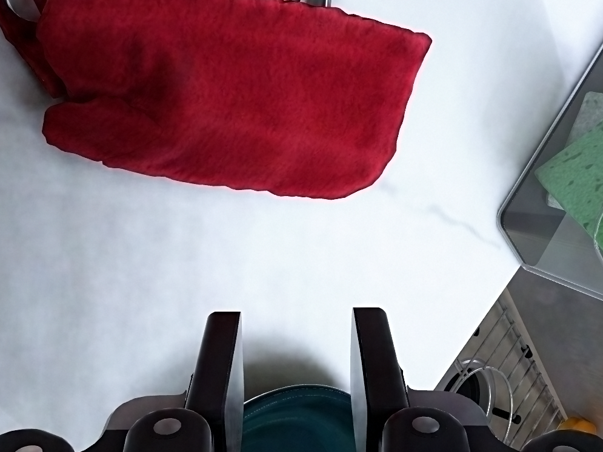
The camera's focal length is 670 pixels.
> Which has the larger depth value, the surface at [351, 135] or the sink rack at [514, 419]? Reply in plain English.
That would be the sink rack at [514, 419].
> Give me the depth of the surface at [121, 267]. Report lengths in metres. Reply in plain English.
0.238 metres or so.
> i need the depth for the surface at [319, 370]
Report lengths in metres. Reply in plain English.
Its depth is about 0.302 metres.
